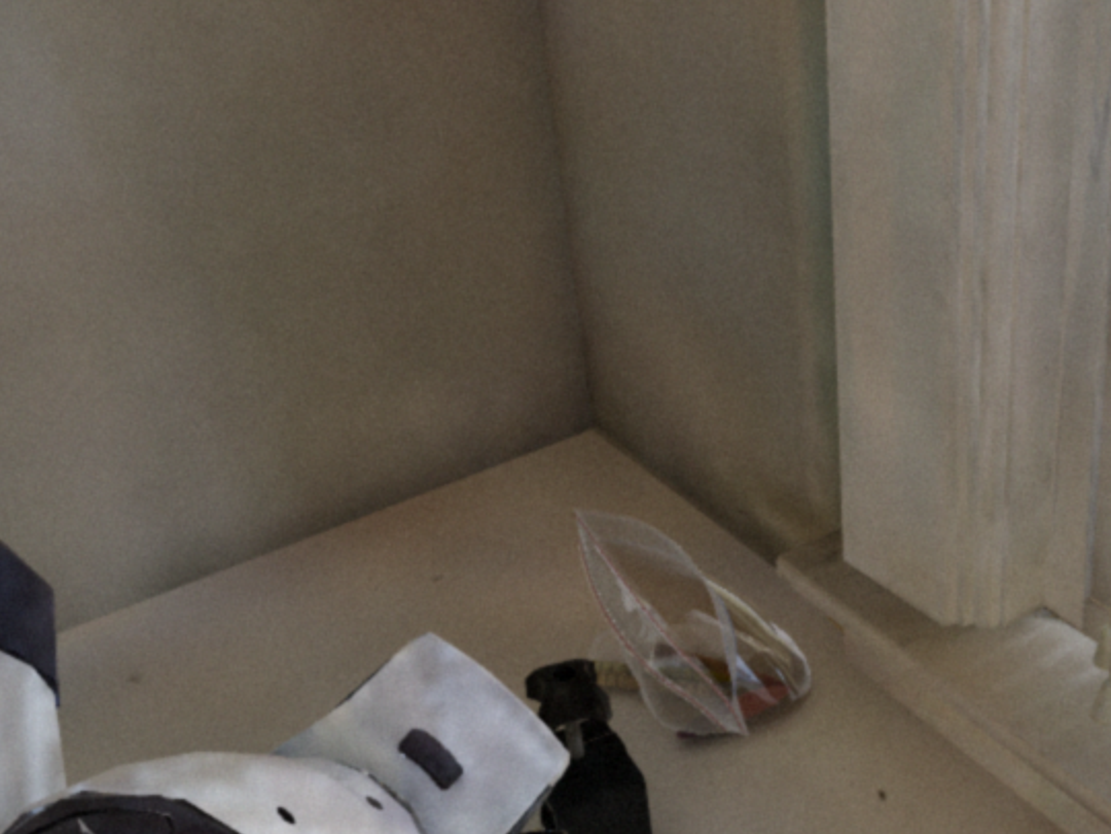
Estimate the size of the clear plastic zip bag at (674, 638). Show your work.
Real size: about 14.2 cm
Opposite edges: (582, 567), (782, 720)
Size in pixels = sqrt((782 - 582)^2 + (720 - 567)^2) = 252 px
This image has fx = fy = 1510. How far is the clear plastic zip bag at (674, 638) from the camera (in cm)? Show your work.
Depth = focal length * real size / size in pixels = 1510 * 14.2 / 252 = 85.1 cm
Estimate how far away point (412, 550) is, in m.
1.02
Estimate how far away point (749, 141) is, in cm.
83.9
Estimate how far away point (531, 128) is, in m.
1.02
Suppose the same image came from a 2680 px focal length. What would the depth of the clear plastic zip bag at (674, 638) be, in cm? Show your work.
Depth = focal length * real size / size in pixels = 2680 * 14.2 / 252 = 151.0 cm
